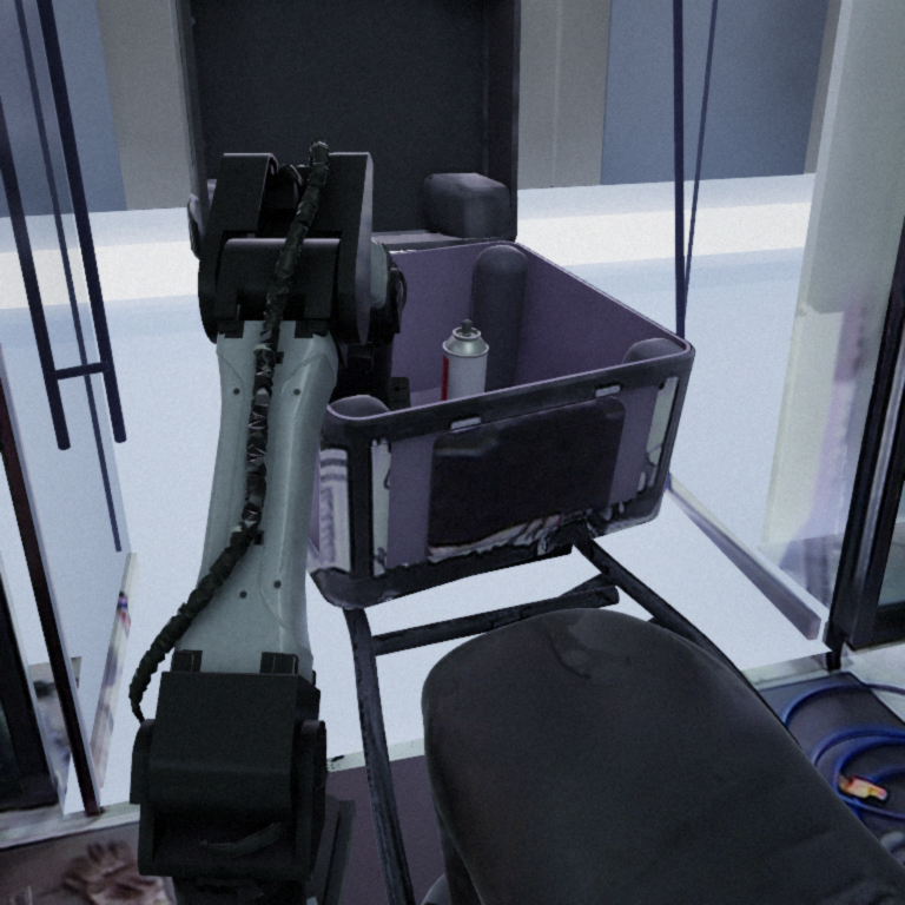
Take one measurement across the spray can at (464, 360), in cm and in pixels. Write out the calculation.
Actual size ≈ 4.9 cm
Edges: (443, 359), (486, 362)
Size in pixels = √((486 - 443)² + (362 - 359)²) = 43 px
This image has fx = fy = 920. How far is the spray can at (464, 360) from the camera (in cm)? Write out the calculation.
Depth = focal length × actual size / size in pixels = 920 × 4.9 / 43 = 104.8 cm
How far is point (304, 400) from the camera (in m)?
0.497
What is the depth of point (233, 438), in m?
0.486
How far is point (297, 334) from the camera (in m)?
0.507
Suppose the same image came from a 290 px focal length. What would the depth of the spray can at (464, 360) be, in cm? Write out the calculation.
Depth = focal length × actual size / size in pixels = 290 × 4.9 / 43 = 33.0 cm
